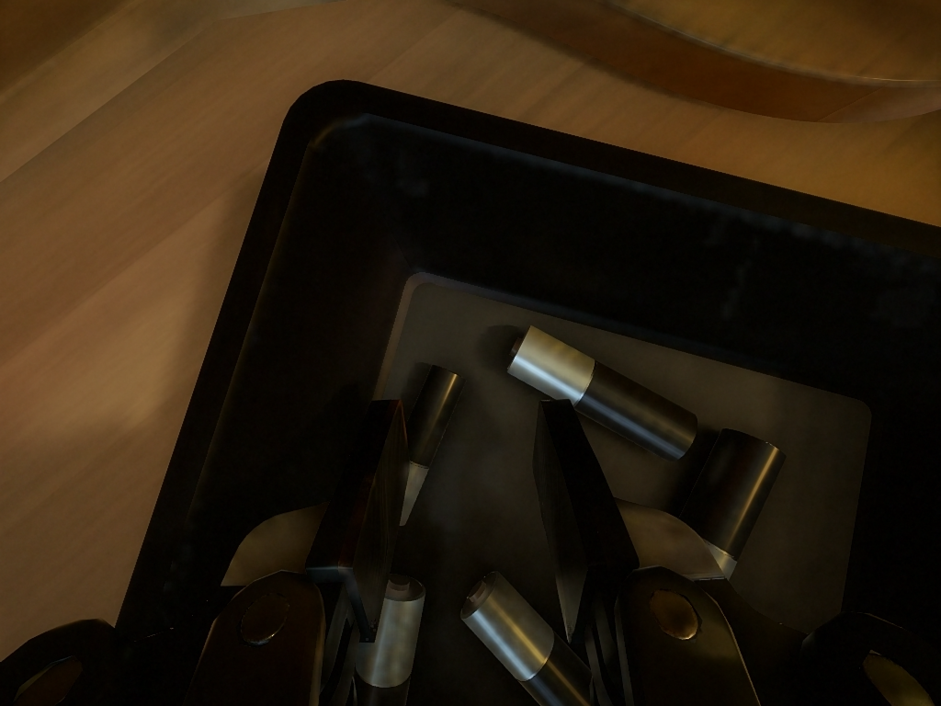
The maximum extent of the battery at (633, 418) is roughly 2.0 inches.
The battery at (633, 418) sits 3.7 inches from the camera.
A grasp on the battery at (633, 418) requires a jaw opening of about 0.6 inches.
